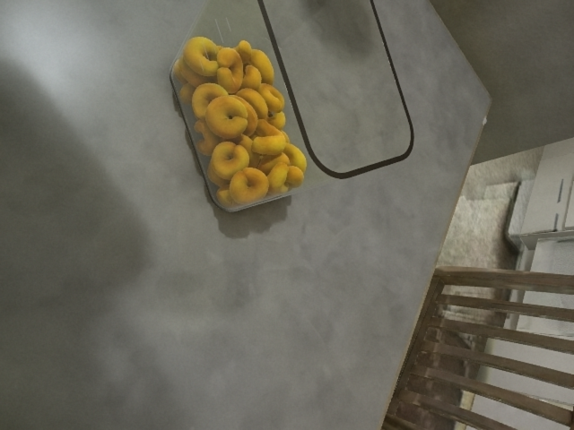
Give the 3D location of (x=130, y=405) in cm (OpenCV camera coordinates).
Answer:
(-11.5, 13.9, 26.4)

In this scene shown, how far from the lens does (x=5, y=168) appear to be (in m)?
0.244

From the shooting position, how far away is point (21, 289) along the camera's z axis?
23.9cm

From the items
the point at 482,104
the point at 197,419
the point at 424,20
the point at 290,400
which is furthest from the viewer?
the point at 482,104

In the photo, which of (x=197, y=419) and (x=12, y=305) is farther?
(x=197, y=419)

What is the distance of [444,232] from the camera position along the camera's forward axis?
52.0cm

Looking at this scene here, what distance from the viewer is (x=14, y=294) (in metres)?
0.237

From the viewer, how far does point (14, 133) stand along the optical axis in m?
0.250

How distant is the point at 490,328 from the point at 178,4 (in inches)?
30.85

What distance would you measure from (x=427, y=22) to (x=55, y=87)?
554 millimetres

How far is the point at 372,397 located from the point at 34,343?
325 millimetres

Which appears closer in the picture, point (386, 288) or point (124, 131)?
point (124, 131)

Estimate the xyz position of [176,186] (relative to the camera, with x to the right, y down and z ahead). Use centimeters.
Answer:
(-9.5, -2.4, 30.9)

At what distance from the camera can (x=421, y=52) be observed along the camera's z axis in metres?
0.561

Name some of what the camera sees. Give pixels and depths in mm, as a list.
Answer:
- chair (528, 279): 747 mm
- clear container (235, 94): 239 mm

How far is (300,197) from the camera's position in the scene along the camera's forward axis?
38.3 cm

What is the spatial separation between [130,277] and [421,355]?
158.9 cm

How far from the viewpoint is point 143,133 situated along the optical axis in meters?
0.301
